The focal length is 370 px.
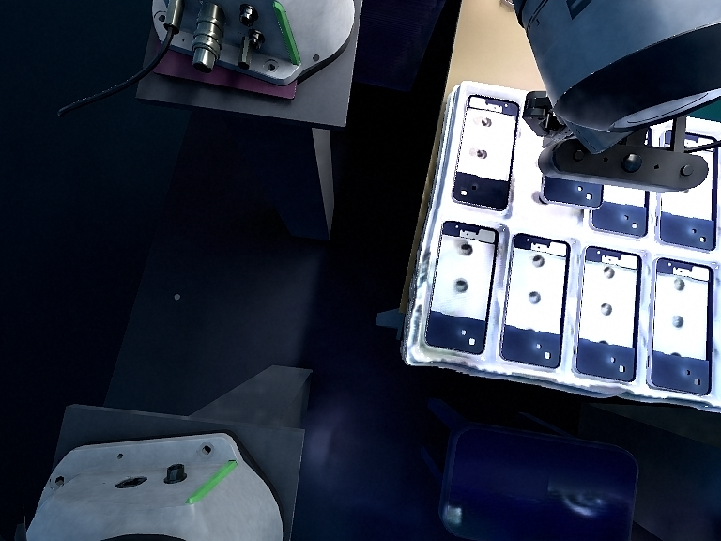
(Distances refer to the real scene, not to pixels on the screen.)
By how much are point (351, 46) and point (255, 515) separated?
49.6 cm

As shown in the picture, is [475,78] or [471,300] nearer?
[471,300]

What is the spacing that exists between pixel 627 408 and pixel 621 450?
0.469m

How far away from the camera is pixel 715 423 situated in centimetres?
104.4

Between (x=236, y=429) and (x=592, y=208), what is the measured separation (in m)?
0.485

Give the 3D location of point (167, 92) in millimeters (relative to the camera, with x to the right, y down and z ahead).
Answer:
(-218, -201, 415)

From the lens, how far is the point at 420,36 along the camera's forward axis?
2.590ft

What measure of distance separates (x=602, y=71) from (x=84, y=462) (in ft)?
1.597

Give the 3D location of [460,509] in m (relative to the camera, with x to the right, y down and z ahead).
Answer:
(0.213, 0.510, 0.784)

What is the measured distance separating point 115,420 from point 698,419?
57.52 inches

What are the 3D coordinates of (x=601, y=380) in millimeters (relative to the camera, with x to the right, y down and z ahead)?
(297, 136, 454)

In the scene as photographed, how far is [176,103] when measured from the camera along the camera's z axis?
41.4cm

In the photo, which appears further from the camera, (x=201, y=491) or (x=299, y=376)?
(x=299, y=376)

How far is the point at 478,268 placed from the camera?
474 mm

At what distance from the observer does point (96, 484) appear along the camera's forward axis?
31.3 cm

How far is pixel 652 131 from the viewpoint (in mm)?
508

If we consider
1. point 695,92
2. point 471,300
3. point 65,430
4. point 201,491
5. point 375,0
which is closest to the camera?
point 695,92

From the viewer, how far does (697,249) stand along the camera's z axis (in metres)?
0.478

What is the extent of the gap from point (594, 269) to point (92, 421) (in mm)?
600

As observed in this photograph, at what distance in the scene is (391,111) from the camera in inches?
44.51

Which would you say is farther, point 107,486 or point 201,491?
point 107,486

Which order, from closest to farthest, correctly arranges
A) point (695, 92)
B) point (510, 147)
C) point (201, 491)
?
point (695, 92) < point (201, 491) < point (510, 147)

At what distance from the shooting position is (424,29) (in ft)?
2.530
